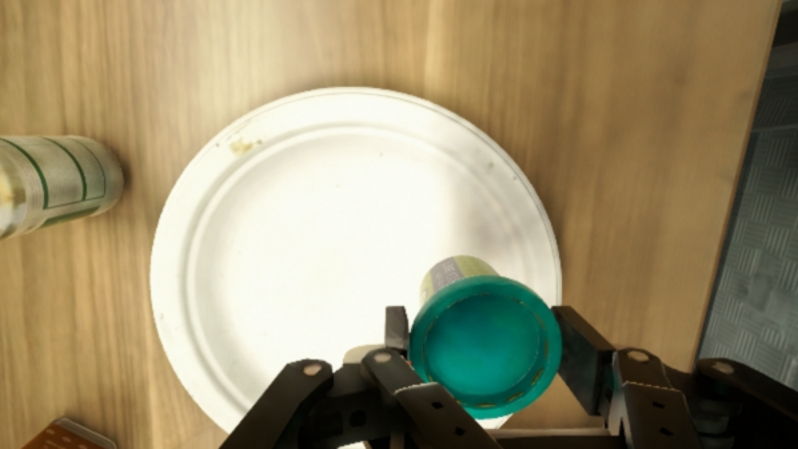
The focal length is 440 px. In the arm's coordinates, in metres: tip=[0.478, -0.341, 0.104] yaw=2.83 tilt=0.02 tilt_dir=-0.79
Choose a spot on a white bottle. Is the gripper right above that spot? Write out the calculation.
White bottle: pixel (15, 179)
Going straight down, the gripper lands at: (461, 296)
Error right in the image ~ -0.175 m
Error up in the image ~ 0.054 m
Image right, in the arm's axes = (cos(yaw), sin(yaw)) = (cos(2.83), sin(2.83)) = (-0.952, 0.307)
Image up, in the arm's axes = (-sin(yaw), cos(yaw)) = (-0.307, -0.952)
Move = error right * image right + error up * image up = -0.175 * (-0.952, 0.307) + 0.054 * (-0.307, -0.952) = (0.150, -0.105) m
Target = tip + move = (0.478, -0.341) + (0.150, -0.105) = (0.628, -0.446) m
Length of the move = sqrt(0.150**2 + (-0.105)**2) = 0.183 m
Lined up (within 0.02 m)? 0.183 >= 0.02, so no
